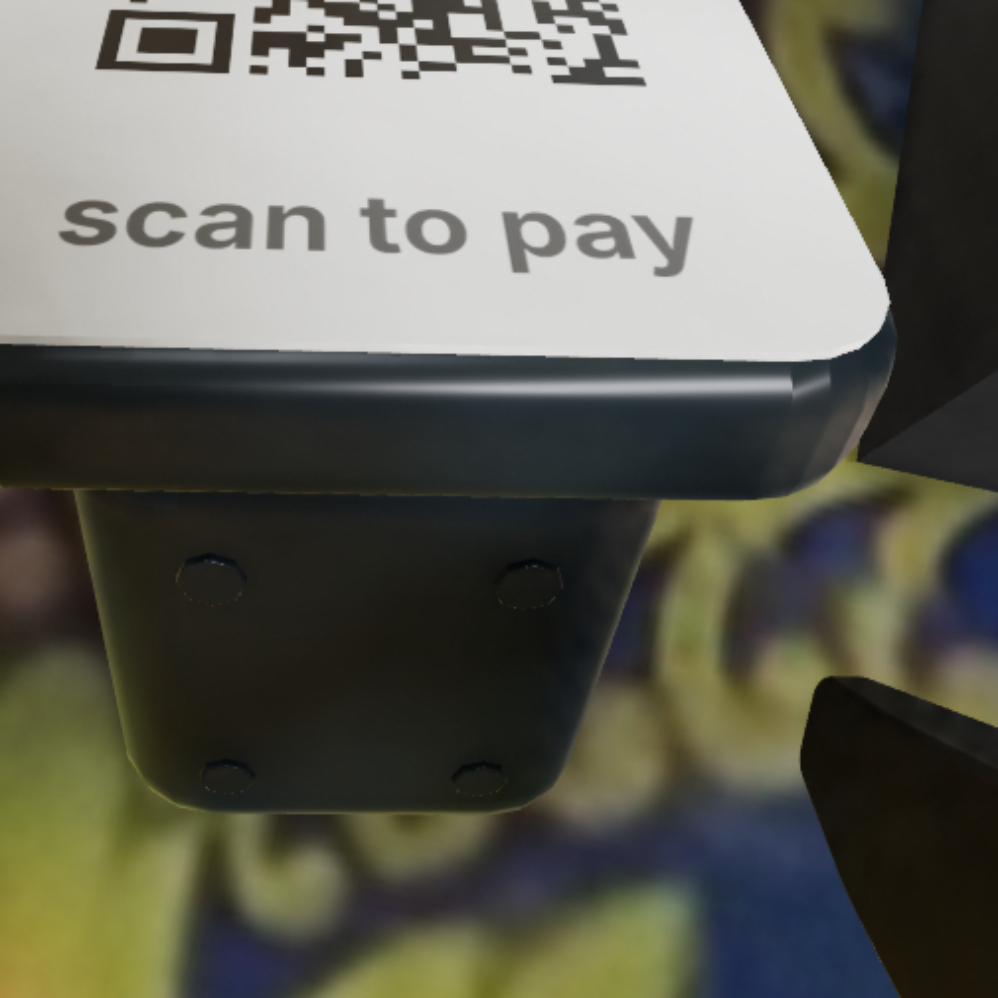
I can touch pixel (651, 208) with my fingertips by moving 2.9 centimetres right, 4.5 centimetres up and 2.6 centimetres forward.
I need to move sideways to line up with pixel (949, 412), and the move is 9.0 centimetres right.
Pixel (251, 746) lies roughly 4.2 centimetres from the fingertips.
The depth of pixel (949, 412) is 17.1 centimetres.
For the jaws to point directly at pixel (949, 412), the camera frame direction is up.
